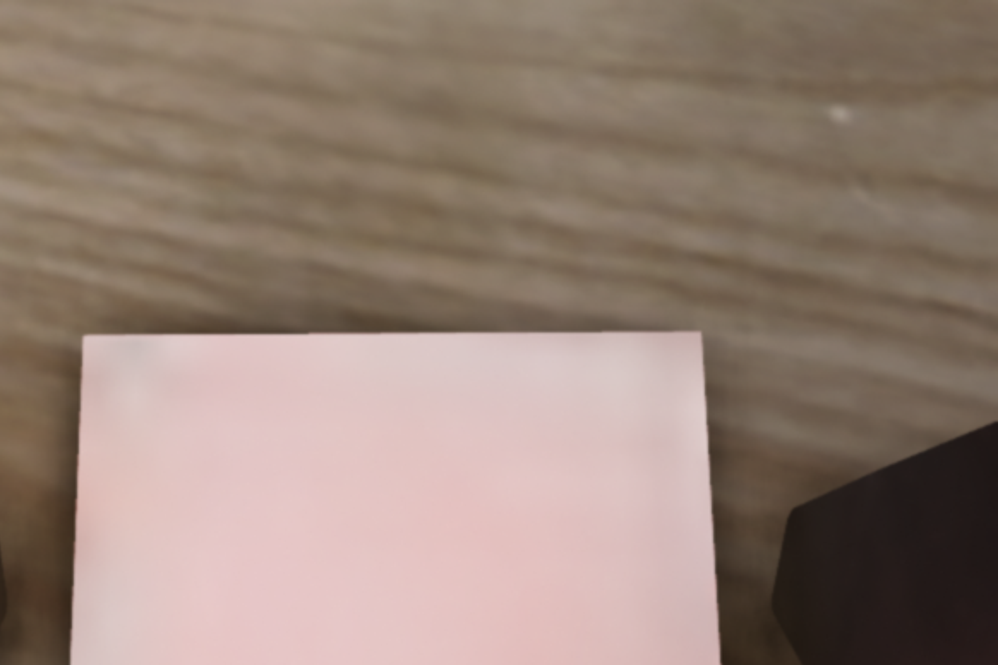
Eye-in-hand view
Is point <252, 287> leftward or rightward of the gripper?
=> left
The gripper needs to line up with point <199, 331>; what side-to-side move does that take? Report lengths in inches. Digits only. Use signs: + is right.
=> -0.8
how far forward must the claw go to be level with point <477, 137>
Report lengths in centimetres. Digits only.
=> 3.3
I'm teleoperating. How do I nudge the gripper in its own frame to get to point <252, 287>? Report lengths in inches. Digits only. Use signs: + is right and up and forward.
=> (-0.6, 0.7, 0.9)
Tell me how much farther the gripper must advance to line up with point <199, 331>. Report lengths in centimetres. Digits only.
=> 1.9
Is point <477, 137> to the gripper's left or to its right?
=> right
